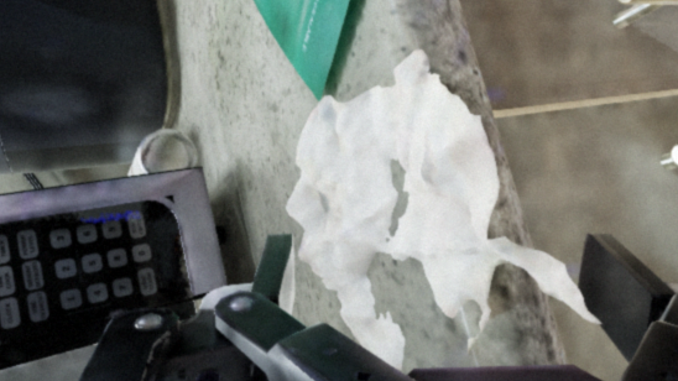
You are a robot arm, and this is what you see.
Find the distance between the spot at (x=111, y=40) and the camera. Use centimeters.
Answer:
Somewhere near 47.1 cm.
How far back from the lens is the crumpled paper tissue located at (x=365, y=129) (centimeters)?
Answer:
Depth: 21.5 cm.
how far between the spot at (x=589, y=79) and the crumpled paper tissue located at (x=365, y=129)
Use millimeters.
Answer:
Somewhere around 147 mm.
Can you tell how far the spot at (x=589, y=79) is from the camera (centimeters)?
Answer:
It's roughly 28.5 cm from the lens.
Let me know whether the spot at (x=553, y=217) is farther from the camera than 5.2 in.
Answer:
Yep.
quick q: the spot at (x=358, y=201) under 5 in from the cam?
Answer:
Nope.
